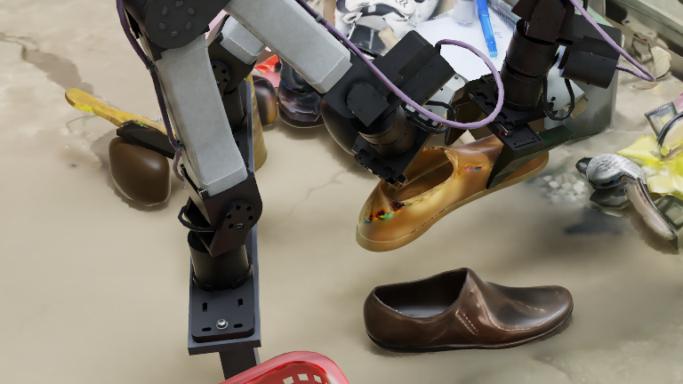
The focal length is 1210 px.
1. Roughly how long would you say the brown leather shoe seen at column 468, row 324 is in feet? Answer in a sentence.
The real-world length of the brown leather shoe seen at column 468, row 324 comes to approximately 0.9 ft.
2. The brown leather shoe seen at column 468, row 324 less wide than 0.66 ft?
Yep
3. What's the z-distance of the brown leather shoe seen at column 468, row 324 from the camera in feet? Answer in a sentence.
The camera is separated from the brown leather shoe seen at column 468, row 324 by 5.0 ft.
